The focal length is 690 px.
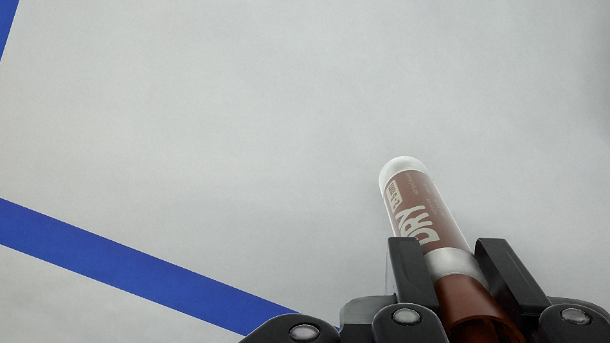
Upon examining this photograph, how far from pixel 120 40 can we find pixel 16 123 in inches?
2.58

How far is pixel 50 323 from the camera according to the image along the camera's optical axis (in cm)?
35.8

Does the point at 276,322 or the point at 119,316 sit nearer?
the point at 276,322

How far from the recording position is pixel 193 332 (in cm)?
35.9

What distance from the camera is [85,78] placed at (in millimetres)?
319

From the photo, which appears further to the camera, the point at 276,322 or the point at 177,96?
the point at 177,96

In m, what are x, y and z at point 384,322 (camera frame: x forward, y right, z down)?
(0.120, 0.014, 0.026)

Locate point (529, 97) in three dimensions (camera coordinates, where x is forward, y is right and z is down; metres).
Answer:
(0.323, 0.106, -0.035)

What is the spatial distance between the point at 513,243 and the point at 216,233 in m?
0.149

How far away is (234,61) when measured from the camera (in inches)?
12.50

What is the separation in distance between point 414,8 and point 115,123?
150mm

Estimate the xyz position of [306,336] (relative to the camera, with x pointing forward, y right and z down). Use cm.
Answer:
(11.4, 0.0, 2.8)

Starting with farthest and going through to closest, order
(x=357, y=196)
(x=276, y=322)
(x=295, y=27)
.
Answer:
(x=357, y=196), (x=295, y=27), (x=276, y=322)

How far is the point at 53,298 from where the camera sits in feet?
1.159

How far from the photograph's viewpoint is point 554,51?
31.6 cm

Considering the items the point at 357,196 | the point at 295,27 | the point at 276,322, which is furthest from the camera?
the point at 357,196

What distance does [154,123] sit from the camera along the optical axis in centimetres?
32.6

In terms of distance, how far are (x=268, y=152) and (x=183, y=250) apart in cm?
6.7

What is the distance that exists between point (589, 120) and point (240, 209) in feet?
0.568

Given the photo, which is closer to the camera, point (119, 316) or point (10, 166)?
point (10, 166)

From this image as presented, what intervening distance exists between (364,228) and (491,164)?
2.74 inches

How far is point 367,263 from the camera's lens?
0.348 meters

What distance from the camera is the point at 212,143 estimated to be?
0.329 metres
